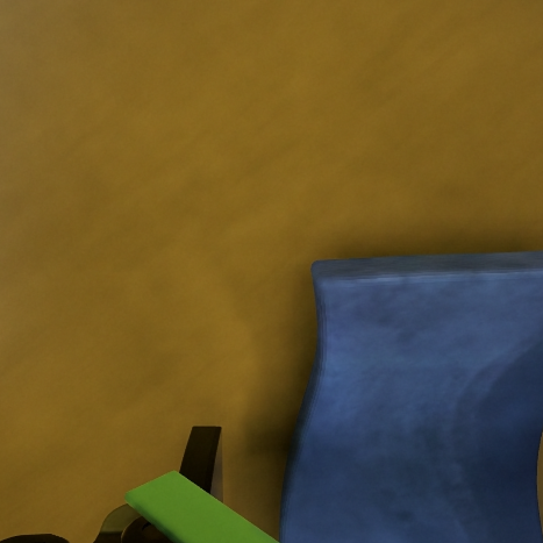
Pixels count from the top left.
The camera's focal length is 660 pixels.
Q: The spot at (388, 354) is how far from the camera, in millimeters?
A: 145
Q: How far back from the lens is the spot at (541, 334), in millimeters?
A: 144
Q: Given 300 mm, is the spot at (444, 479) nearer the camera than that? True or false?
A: True
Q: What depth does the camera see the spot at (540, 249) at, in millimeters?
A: 162
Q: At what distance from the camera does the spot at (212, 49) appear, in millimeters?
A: 151
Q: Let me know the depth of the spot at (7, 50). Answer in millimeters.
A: 151
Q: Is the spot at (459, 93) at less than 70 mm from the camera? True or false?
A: False
